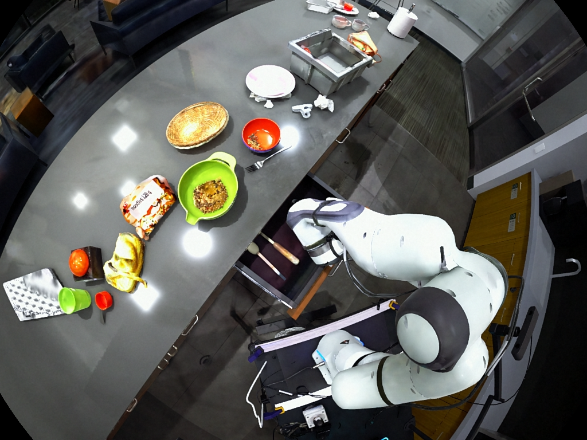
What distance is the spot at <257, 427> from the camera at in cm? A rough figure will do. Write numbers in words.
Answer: one hundred thirty-one centimetres
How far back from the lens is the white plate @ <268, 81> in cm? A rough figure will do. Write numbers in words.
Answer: ninety centimetres
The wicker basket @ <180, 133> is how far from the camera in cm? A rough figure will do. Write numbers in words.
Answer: seventy-seven centimetres
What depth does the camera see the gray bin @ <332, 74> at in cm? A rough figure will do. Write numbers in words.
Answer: seventy-seven centimetres
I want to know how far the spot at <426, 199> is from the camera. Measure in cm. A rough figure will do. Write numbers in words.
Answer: two hundred three centimetres
